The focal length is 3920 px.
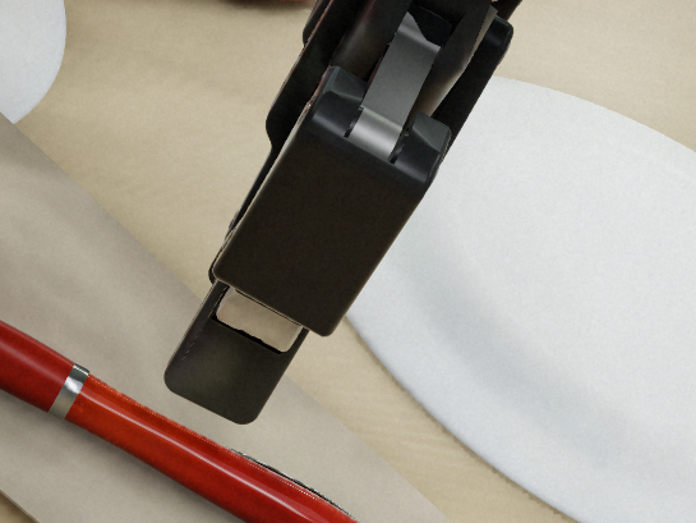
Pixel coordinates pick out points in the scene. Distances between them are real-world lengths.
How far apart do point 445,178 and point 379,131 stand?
247 millimetres

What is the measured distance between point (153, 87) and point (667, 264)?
140 mm

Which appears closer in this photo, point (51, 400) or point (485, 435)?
point (51, 400)

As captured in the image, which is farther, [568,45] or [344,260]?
[568,45]

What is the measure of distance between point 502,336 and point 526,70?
147mm

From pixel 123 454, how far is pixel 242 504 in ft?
0.09

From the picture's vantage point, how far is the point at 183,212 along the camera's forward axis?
94.1 centimetres

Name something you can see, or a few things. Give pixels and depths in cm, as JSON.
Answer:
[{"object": "red pen", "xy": [35, 367], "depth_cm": 84.0}]

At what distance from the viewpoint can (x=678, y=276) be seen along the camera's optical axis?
1004 millimetres

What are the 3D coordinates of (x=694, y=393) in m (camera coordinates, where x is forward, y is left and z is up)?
(0.964, -0.085, -0.032)

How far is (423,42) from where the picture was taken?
758 mm

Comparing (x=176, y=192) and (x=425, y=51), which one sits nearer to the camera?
(x=425, y=51)

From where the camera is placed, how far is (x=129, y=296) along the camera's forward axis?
2.924 ft

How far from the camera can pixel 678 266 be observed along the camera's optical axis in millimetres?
1008

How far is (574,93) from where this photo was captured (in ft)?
3.53

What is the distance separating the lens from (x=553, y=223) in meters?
0.99

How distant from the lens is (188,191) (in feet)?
3.11

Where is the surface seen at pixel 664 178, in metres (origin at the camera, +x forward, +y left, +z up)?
(1.040, -0.084, 0.022)
